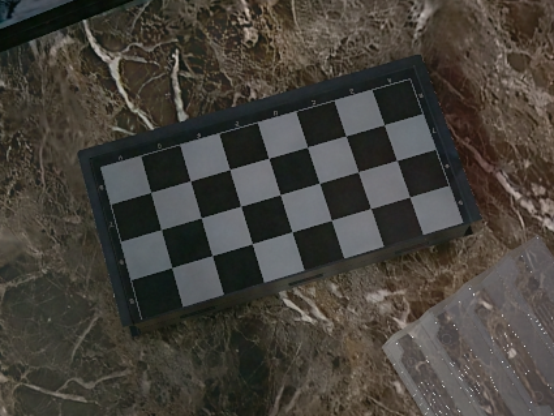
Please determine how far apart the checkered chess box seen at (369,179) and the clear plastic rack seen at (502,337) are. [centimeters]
13.6 centimeters
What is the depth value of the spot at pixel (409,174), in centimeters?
65.2 centimeters
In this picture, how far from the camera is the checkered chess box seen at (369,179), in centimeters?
65.2 centimeters
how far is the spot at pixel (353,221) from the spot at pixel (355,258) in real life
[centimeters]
2.5 centimeters
